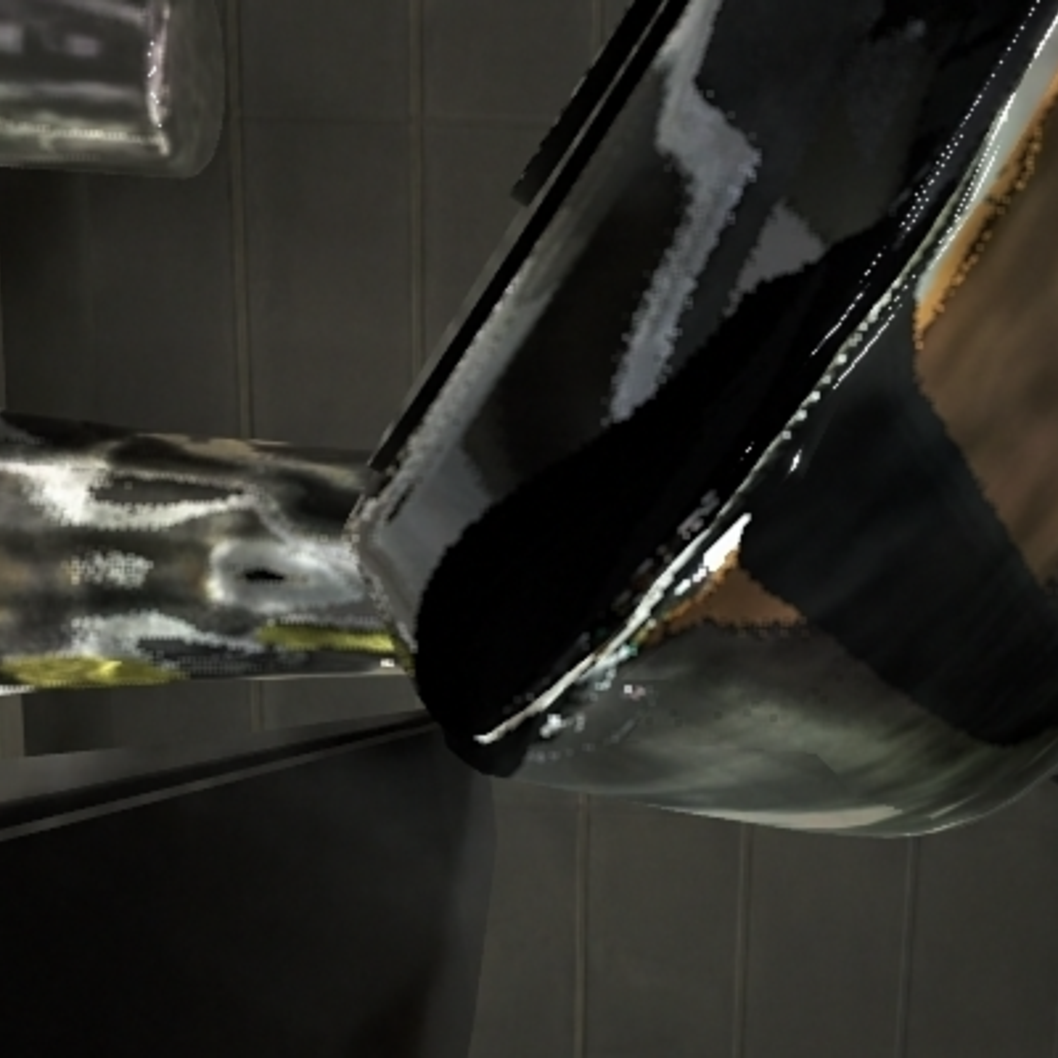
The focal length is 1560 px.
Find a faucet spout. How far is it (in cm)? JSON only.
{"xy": [752, 577], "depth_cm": 5.2}
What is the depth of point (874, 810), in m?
0.088
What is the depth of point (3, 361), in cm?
37.6
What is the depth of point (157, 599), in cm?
29.6
